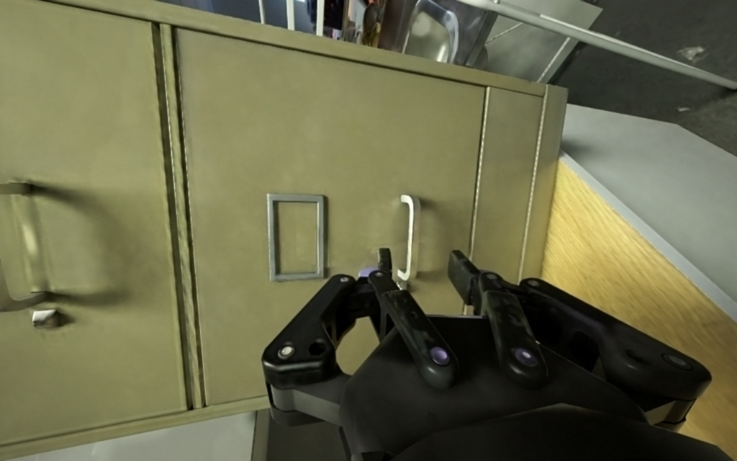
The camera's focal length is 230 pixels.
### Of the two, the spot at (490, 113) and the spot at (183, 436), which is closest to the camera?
The spot at (490, 113) sits closer.

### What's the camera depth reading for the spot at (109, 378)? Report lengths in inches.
8.1 inches.

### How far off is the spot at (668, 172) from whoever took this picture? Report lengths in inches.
Roughly 16.8 inches from the viewpoint.

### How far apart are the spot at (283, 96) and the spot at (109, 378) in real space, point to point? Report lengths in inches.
Roughly 11.9 inches in a straight line.

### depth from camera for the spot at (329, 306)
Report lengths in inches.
I'd say 3.8 inches.

